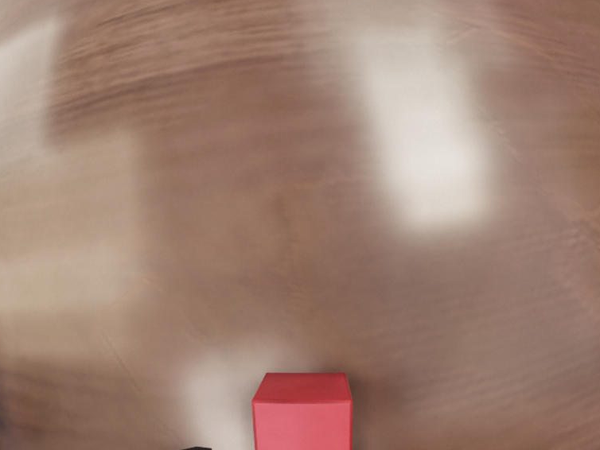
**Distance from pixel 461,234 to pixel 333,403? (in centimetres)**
8 centimetres

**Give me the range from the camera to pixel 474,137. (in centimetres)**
13 centimetres

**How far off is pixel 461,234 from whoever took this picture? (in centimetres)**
13 centimetres

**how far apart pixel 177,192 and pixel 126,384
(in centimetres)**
8 centimetres

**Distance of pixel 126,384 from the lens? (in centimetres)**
13 centimetres

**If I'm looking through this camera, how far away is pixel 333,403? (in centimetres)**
9 centimetres

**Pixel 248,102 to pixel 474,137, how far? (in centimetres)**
9 centimetres

